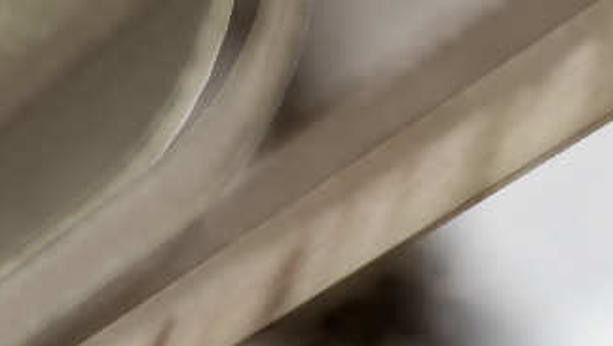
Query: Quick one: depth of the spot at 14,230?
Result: I'd estimate 23.0 cm.
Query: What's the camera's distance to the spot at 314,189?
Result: About 18.4 cm from the camera.
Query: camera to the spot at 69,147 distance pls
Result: Roughly 26.0 cm.
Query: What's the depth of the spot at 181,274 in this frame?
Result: Somewhere near 19.5 cm.
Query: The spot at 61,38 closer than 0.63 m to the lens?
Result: Yes
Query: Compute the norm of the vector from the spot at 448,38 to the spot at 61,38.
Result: 21.3 cm
